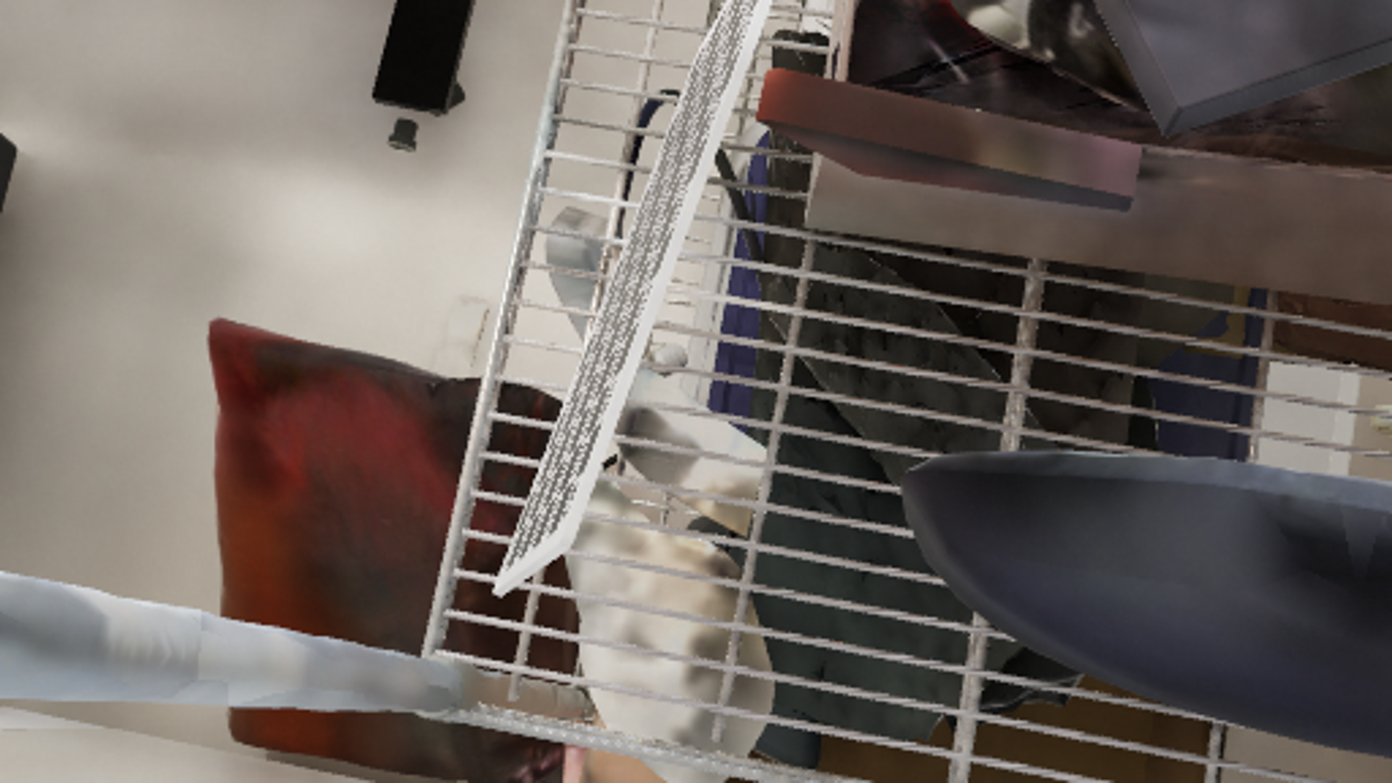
Taking its longest dimension, the reddish-brown box at pixel 860,131 measures about 14 centimeters.
The depth of the reddish-brown box at pixel 860,131 is 59 centimeters.
From the viewpoint of this photo, the calibration board at pixel 694,126 is 67 centimeters away.
